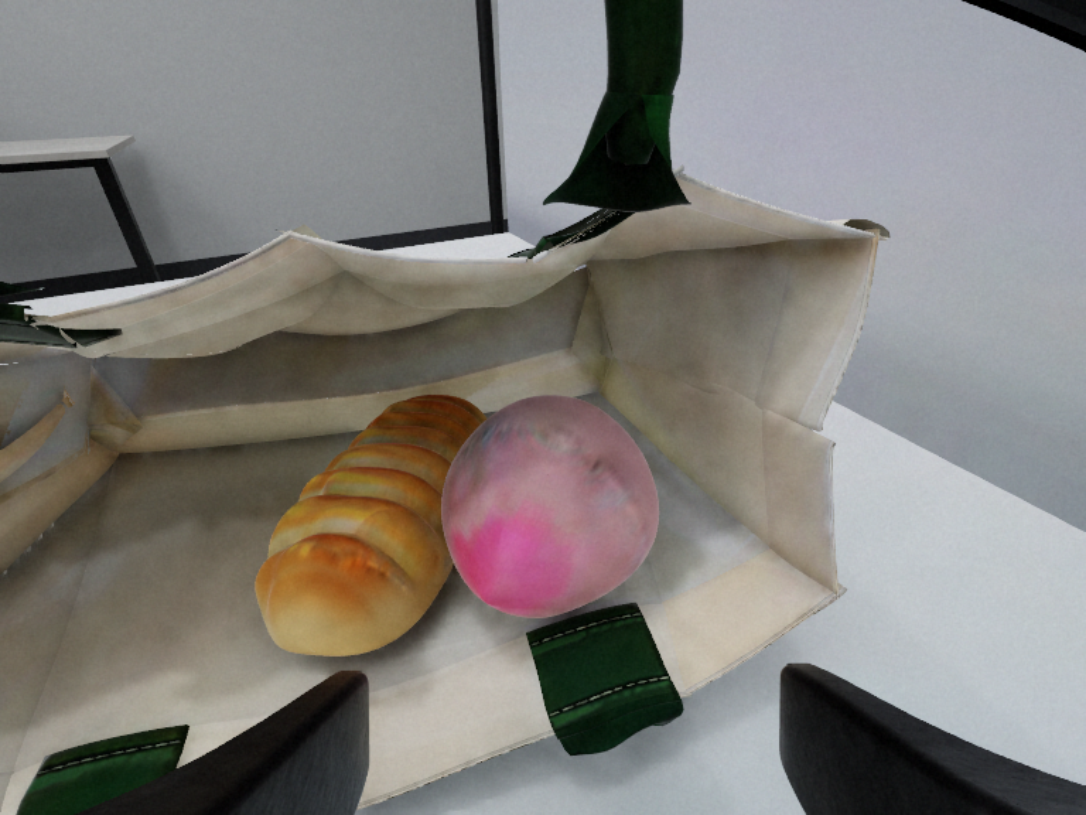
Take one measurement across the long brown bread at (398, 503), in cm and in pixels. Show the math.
True size ≈ 13.5 cm
Endpoints: (288, 651), (473, 404)
Size in the image = sqrt((473 - 288)^2 + (651 - 404)^2) = 309 px
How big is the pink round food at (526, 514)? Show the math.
True size ≈ 6.8 cm
Endpoints: (449, 553), (643, 456)
Size in the image = sqrt((643 - 449)^2 + (553 - 456)^2) = 217 px
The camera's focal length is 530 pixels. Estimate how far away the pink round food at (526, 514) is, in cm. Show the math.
Distance = focal length * true size / size in the image = 530 * 6.8 / 217 = 16.6 cm
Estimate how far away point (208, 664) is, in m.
0.18
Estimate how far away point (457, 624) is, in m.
0.19
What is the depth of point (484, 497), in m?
0.16
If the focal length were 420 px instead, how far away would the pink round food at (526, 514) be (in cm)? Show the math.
Distance = focal length * true size / size in the image = 420 * 6.8 / 217 = 13.2 cm
